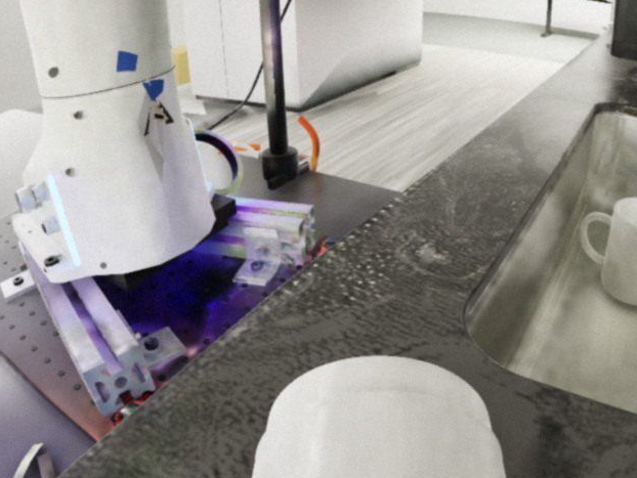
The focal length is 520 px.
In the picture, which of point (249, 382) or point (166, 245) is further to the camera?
point (166, 245)

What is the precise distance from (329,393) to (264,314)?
5.31 inches

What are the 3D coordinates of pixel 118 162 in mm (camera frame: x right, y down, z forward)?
(-146, -56, 358)

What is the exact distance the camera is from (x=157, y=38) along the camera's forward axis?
1.140ft

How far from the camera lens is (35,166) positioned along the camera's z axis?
0.39 meters

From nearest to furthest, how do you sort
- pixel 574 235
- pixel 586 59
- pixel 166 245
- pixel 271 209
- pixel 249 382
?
pixel 249 382
pixel 166 245
pixel 271 209
pixel 574 235
pixel 586 59

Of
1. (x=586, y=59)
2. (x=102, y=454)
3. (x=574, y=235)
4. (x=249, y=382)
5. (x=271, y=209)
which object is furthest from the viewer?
(x=586, y=59)

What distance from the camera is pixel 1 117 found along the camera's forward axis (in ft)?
3.76

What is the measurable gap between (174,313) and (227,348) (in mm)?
213

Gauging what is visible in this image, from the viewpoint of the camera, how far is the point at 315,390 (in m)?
0.13

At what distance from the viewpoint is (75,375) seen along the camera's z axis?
0.37 meters

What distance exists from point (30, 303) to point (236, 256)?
211mm

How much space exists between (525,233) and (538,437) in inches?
7.25

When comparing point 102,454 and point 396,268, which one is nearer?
point 102,454

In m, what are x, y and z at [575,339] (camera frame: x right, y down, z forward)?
(0.228, 0.090, 0.420)

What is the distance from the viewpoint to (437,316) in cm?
24.5

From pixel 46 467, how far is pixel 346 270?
0.821 feet

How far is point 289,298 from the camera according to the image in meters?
0.27

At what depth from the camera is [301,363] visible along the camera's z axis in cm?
22.4

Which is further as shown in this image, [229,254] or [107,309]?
[229,254]

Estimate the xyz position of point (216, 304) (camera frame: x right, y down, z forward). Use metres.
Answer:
(-0.088, 0.056, 0.440)

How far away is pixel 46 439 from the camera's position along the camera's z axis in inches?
13.05

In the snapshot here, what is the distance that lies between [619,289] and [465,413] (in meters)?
0.42
